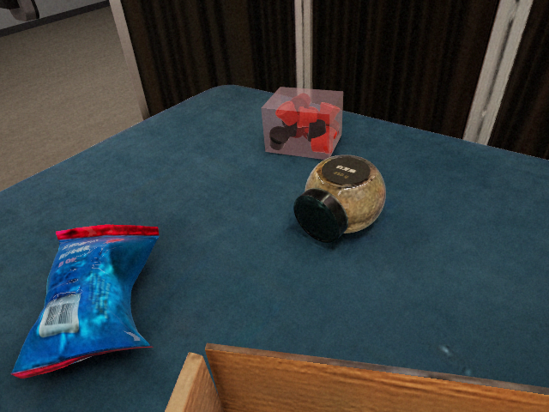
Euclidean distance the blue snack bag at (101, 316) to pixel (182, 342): 81 millimeters
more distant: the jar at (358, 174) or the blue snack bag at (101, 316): The jar
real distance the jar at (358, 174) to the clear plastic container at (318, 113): 154 millimeters
